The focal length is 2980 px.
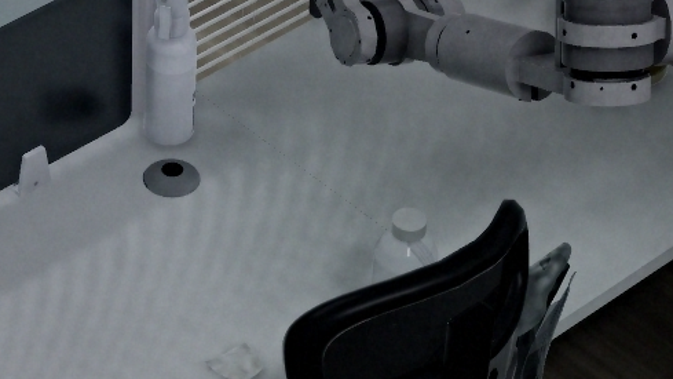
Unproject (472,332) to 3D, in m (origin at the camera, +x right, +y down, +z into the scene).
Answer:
(0.134, 0.141, 2.940)

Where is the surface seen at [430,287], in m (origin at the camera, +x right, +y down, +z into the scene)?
(0.092, 0.096, 2.921)

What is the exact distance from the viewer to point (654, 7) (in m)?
2.896

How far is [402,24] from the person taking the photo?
3.169 meters

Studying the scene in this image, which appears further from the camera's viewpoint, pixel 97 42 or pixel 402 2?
pixel 97 42

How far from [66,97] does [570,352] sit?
123.2 cm

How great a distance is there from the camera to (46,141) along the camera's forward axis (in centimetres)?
357.9

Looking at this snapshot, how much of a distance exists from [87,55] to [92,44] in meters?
0.015

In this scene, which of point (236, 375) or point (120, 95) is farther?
point (120, 95)

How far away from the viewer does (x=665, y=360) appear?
4527 mm

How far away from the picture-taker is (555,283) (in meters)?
3.263

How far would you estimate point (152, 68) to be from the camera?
360.4 centimetres

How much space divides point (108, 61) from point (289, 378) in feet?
2.519

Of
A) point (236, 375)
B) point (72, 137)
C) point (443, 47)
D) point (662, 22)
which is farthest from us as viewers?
point (72, 137)

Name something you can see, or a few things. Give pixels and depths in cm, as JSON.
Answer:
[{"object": "office chair", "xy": [463, 313], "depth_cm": 294.8}, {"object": "crumpled white tissue", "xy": [230, 367], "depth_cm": 338.3}]

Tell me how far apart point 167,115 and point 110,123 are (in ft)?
0.236

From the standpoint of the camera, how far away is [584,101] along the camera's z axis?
9.427ft

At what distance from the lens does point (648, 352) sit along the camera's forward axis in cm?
453.8
